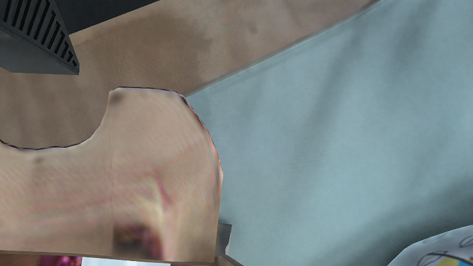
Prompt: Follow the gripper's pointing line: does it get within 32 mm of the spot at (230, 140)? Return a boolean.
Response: False

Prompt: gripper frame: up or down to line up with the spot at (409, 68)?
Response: Up

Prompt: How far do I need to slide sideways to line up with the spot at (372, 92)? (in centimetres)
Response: Right: 15.2 cm

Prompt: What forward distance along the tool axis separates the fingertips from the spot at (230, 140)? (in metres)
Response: 0.107 m

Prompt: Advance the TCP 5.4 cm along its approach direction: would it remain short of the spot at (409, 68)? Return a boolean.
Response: True

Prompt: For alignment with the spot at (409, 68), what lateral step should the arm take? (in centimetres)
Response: Right: 17.6 cm

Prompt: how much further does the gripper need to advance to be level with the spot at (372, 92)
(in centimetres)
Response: 11.6 cm

